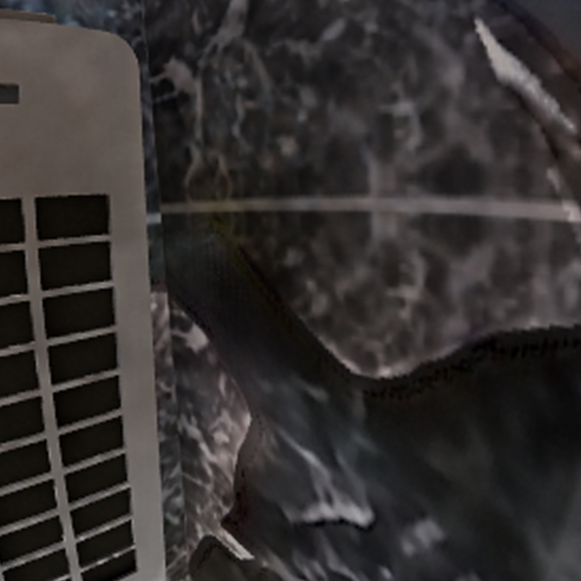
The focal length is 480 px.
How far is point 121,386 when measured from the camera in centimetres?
17.6

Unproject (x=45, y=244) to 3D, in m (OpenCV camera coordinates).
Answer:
(-0.081, -0.016, 0.145)

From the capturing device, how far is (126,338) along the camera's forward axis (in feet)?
0.58

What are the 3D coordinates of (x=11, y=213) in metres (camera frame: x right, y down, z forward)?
(-0.089, -0.027, 0.136)

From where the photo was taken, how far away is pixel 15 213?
13.8 centimetres

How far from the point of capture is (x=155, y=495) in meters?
0.20

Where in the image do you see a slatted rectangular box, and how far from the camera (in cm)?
(41,497), 15.3 cm

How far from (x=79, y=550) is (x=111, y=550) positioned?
1.7cm

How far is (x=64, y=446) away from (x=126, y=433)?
0.03 m

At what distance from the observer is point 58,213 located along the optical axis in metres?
0.15

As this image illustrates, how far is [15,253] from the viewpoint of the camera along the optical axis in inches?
5.47

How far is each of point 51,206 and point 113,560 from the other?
0.517 feet

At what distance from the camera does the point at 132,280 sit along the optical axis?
0.17 metres

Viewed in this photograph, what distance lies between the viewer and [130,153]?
0.17m

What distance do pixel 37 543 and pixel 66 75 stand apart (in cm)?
18.1
